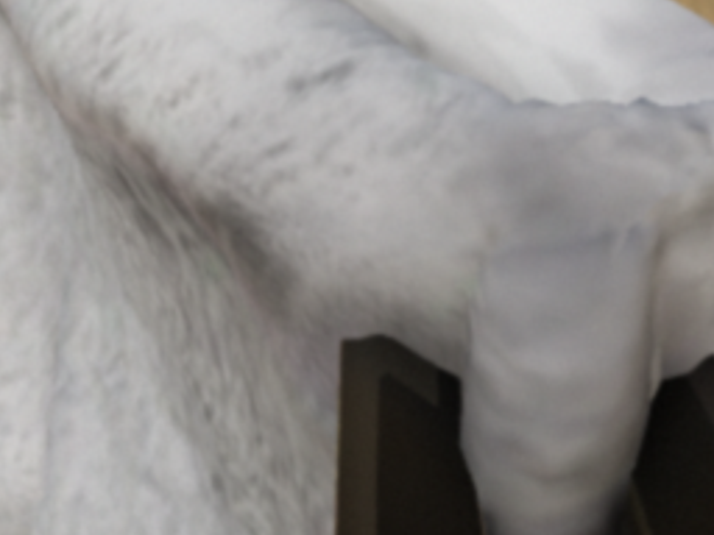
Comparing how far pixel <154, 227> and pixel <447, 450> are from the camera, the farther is pixel <154, 227>.
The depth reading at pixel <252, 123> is 0.096 meters.
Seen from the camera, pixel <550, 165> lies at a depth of 0.071 meters.
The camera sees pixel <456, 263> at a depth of 0.073 meters.
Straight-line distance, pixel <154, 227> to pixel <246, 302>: 0.026 meters.
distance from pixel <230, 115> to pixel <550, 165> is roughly 0.034 meters
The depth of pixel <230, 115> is 0.099 meters.
